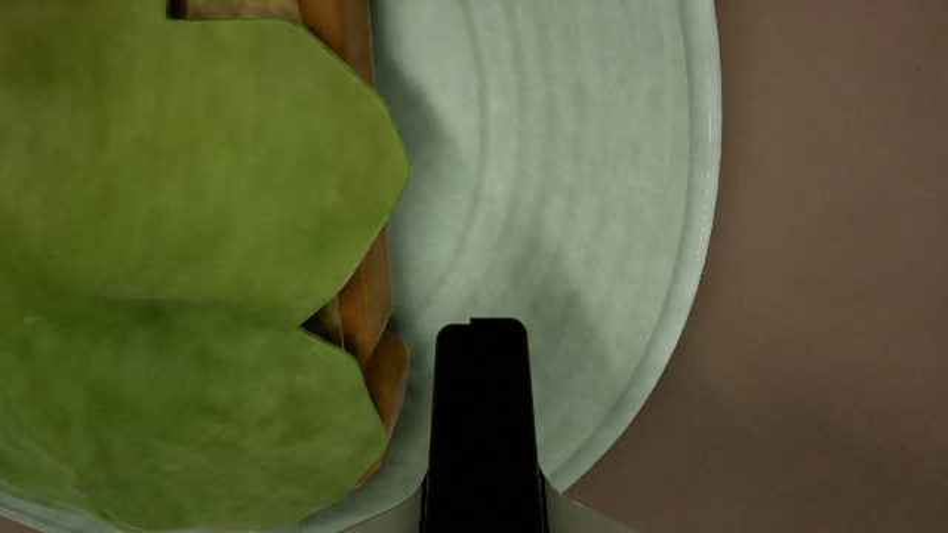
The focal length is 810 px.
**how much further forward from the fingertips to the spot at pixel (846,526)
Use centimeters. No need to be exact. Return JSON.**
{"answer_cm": 3}

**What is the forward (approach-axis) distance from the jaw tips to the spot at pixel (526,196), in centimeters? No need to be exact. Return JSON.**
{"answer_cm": 4}

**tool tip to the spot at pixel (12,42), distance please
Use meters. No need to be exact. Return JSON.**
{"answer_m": 0.07}

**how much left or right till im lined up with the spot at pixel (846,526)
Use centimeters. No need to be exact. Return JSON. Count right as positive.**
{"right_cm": 8}

